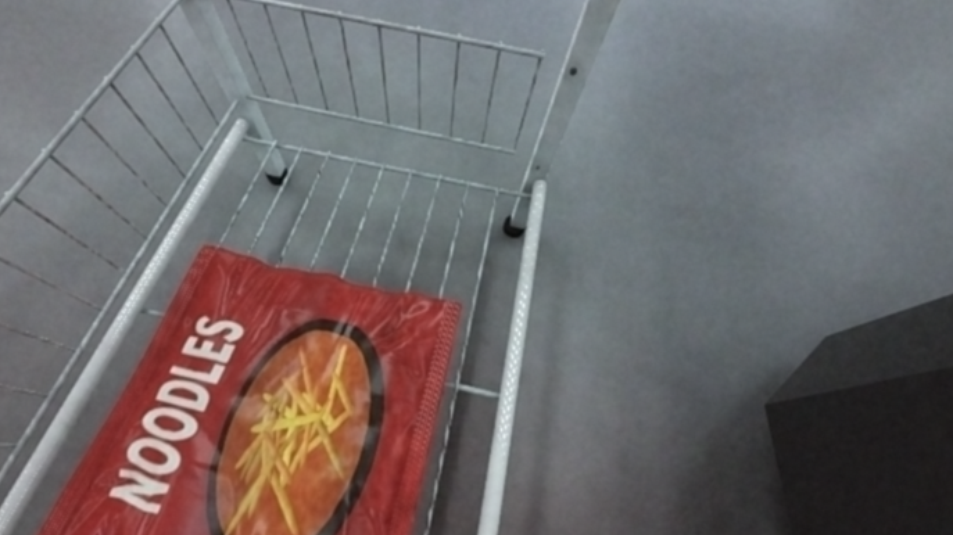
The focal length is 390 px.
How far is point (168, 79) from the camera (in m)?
0.454
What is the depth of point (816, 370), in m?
0.265
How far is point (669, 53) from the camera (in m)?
0.503
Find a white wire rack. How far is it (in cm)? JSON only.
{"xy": [548, 144], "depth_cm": 27.7}
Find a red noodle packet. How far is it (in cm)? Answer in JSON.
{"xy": [242, 521], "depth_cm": 18.2}
